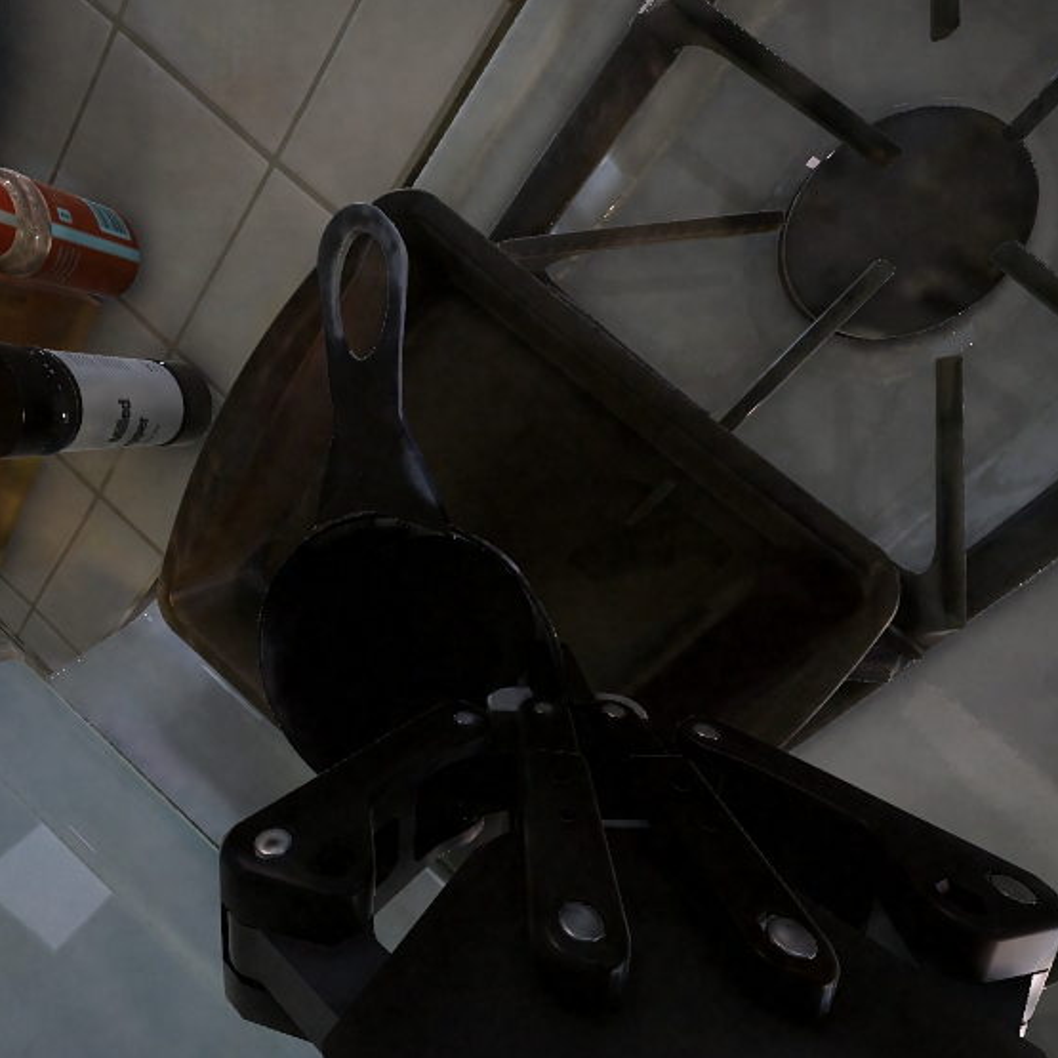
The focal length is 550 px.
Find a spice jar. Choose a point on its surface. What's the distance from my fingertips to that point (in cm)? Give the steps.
Where the fingertips would meet: pixel (543, 669), depth ≈ 17.0 cm
Spice jar: pixel (40, 239), depth ≈ 24.7 cm
Ahead = object depth − fingertip depth = 24.7 − 17.0 = 7.7 cm
Right of the fingertips ≈ -21.4 cm
Down from the fingertips ≈ -17.4 cm
Straight-line distance = √(ahead² + right² + down²) = √(7.7² + (-21.4)² + (-17.4)²) = 28.6 cm
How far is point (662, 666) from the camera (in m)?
0.24
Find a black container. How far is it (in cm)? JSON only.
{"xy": [460, 605], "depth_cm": 19.7}
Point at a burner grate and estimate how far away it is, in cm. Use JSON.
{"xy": [572, 147], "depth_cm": 22.7}
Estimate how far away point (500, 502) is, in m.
0.24
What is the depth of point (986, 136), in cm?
20.0
